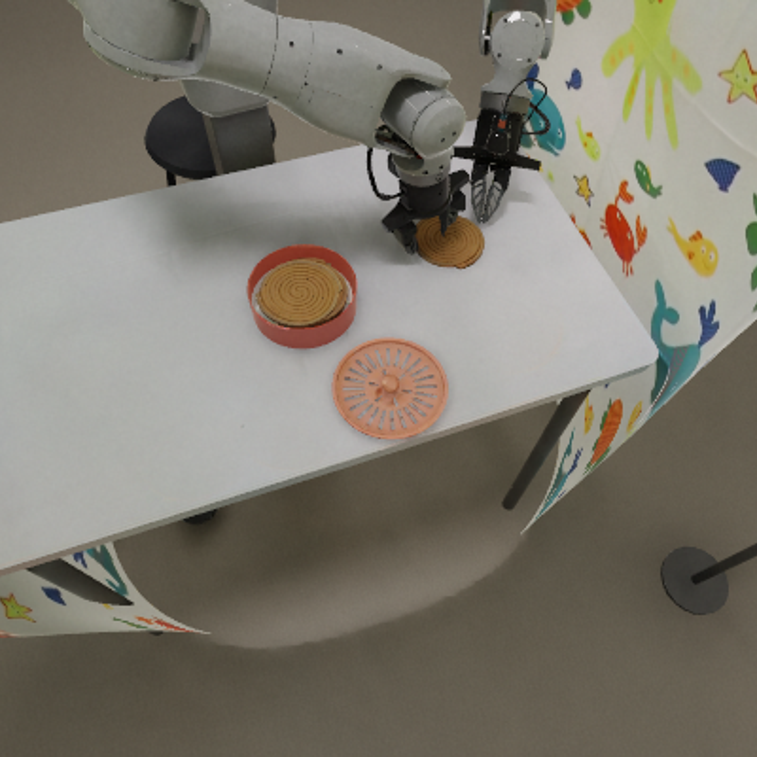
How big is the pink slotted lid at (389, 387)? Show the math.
Actual span ≈ 16.3 cm
Opposite edges: (331, 387), (448, 387)
Span in pixels = 448 − 331 = 117 px
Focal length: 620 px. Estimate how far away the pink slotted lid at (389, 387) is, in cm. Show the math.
Depth = focal length × actual span ÷ span in pixels = 620 × 16.3 ÷ 117 = 86.4 cm
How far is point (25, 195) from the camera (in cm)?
199.9
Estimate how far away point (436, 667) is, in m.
1.37
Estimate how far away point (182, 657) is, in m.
1.35
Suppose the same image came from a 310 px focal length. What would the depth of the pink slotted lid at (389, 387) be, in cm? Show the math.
Depth = focal length × actual span ÷ span in pixels = 310 × 16.3 ÷ 117 = 43.2 cm
